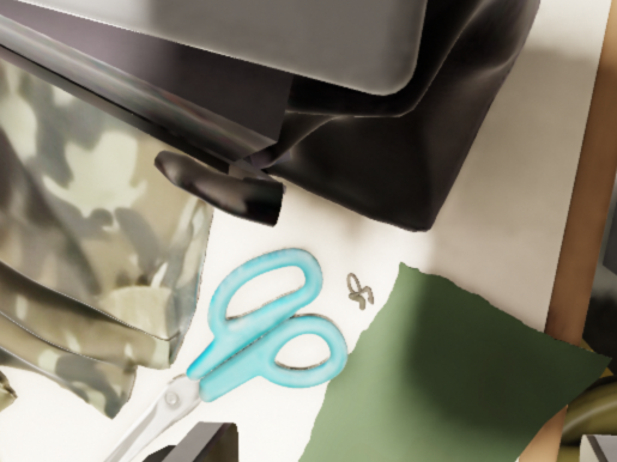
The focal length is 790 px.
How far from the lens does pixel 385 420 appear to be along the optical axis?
453 millimetres

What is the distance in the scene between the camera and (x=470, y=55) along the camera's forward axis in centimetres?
38.2

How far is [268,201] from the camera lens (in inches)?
11.81

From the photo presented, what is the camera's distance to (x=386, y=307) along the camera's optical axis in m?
0.446

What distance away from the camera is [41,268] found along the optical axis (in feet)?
1.451

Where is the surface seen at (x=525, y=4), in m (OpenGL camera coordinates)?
(0.110, 0.115, -0.394)

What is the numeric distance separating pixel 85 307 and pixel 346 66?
0.950 ft

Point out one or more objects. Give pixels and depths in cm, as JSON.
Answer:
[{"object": "blue handled scissors", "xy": [235, 338], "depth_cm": 45.4}]

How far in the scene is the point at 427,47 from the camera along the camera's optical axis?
0.301m

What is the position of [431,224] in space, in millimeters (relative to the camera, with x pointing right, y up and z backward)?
(70, 4, -436)

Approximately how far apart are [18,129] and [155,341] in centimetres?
13.7

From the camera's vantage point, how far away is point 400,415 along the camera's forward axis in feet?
1.480

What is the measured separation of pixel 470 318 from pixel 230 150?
0.210 meters

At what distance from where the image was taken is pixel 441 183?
43.1 centimetres
